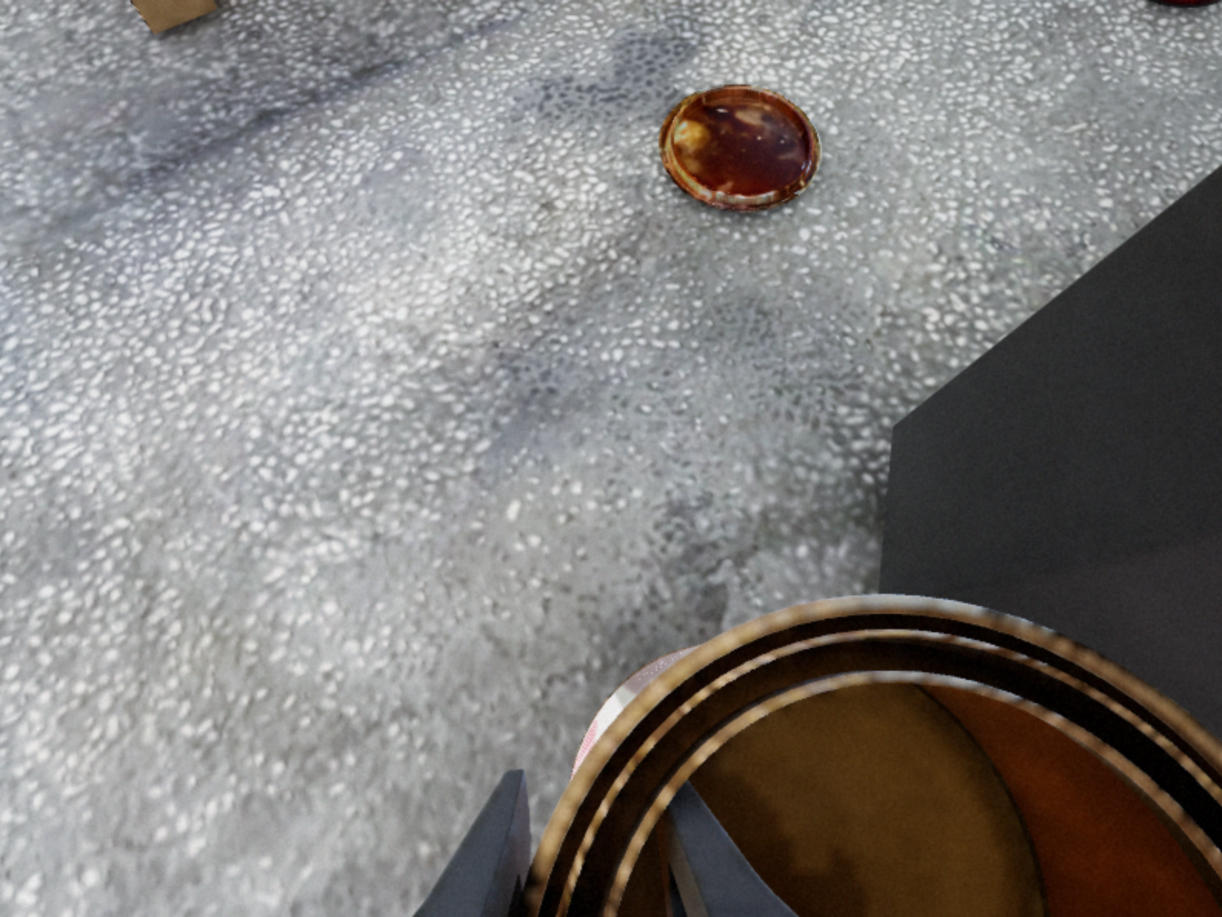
Operator: How wide is the brown stained can lid where the fingers would close on it in centimetres? Number only.
Robot: 10.8
